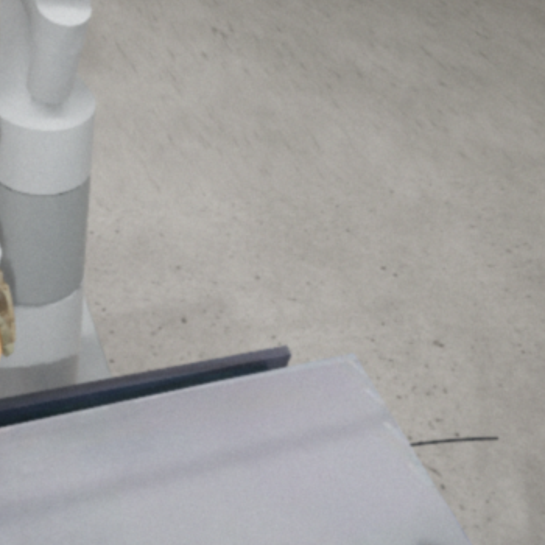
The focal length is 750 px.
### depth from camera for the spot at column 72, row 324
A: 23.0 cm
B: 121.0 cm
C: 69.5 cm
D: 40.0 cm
B

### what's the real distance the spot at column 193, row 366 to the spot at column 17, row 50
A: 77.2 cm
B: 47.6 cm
B

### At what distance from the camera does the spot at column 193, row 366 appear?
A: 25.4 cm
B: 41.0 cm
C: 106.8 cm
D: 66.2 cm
C

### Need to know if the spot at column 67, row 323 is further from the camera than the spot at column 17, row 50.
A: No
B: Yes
B

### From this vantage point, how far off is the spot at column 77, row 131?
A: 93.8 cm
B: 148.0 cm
A

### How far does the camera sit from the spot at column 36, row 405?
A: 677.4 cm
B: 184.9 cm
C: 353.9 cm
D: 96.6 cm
D

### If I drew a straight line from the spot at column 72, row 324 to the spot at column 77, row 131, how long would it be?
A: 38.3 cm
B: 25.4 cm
A

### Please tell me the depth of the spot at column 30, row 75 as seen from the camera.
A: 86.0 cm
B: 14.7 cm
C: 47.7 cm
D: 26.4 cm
A

